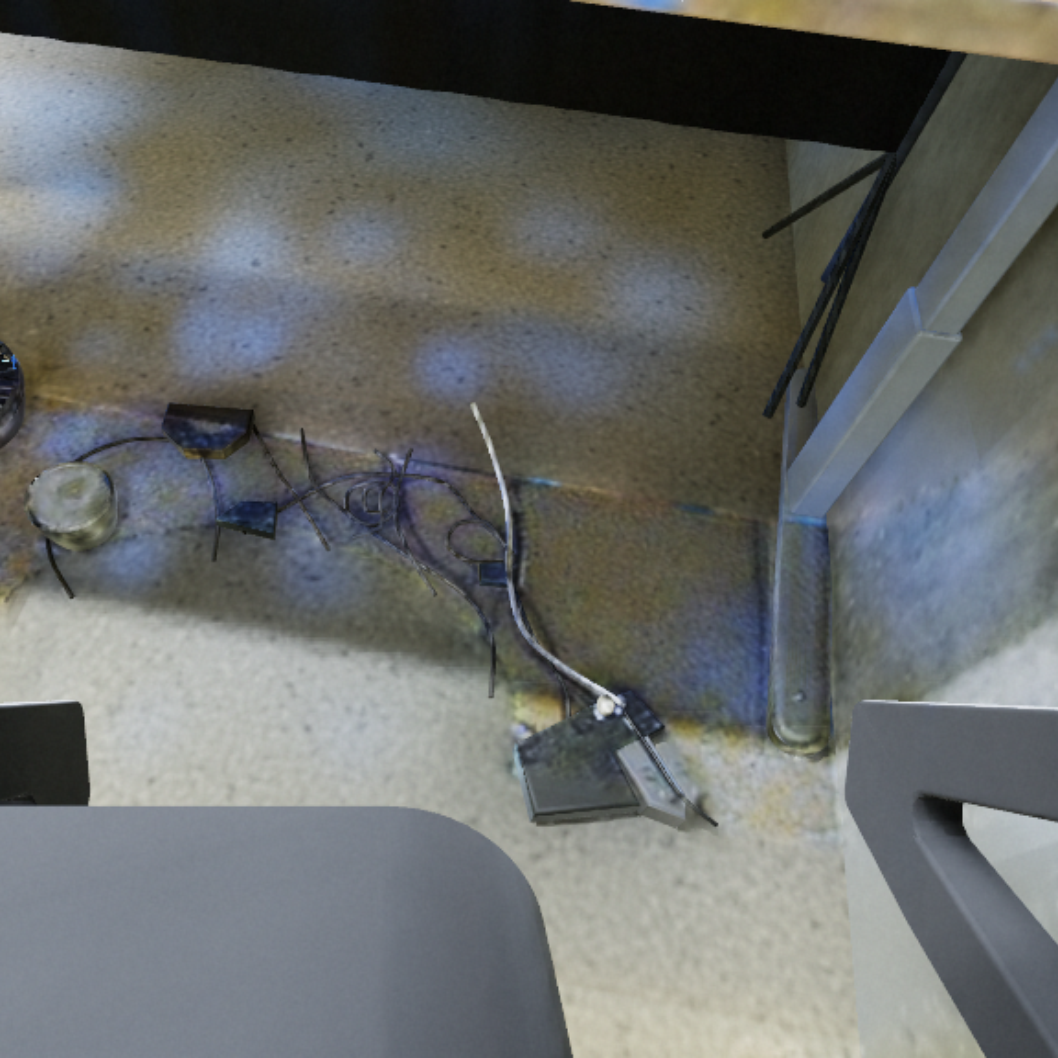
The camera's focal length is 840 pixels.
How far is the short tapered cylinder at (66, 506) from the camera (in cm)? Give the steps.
Actual size ~ 12.0 cm
Endpoints: (24, 506), (117, 506)
Size in pixels = 117 - 24 = 93 px
Depth = focal length * actual size / size in pixels = 840 * 12.0 / 93 = 108.4 cm
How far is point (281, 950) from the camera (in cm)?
2.4
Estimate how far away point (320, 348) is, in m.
1.419
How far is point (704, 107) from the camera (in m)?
1.147
